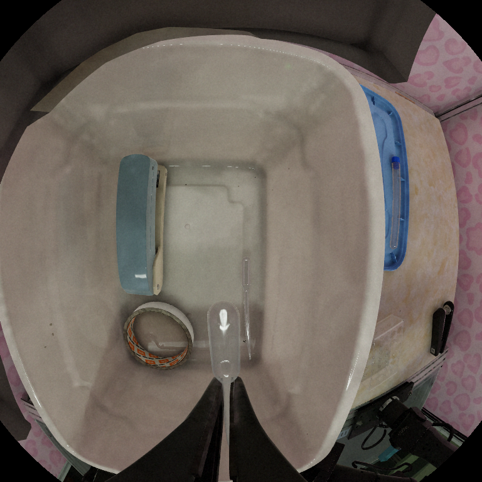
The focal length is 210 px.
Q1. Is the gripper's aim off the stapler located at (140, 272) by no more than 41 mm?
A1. no

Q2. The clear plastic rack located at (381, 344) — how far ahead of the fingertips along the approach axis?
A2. approximately 152 mm

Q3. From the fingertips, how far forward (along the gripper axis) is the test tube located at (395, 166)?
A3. approximately 223 mm

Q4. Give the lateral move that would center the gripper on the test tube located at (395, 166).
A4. 269 mm right

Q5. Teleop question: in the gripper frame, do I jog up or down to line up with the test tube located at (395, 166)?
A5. up

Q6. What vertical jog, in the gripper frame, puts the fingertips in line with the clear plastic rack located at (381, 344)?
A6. 138 mm down

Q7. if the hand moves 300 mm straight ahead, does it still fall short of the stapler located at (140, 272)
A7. no

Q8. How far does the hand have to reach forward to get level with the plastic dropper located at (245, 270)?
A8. approximately 161 mm

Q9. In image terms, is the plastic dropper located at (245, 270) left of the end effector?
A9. no

